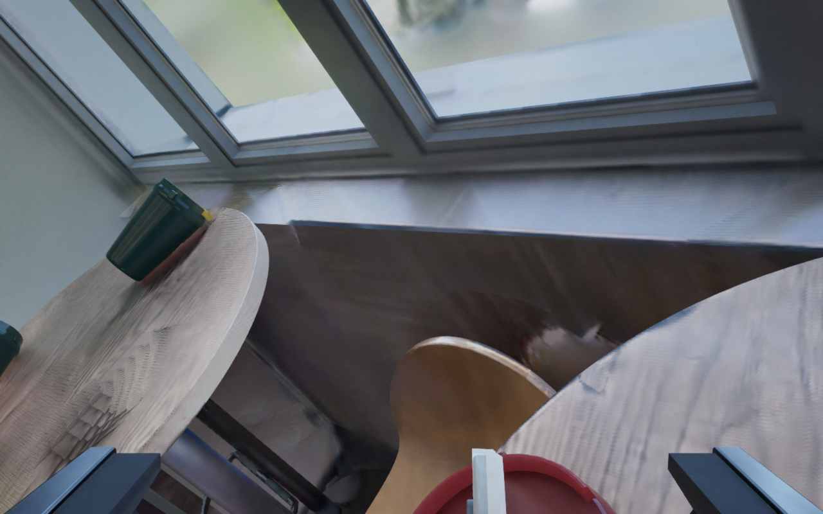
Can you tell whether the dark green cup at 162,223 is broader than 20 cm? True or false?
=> false
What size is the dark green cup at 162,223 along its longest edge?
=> 11.4 cm
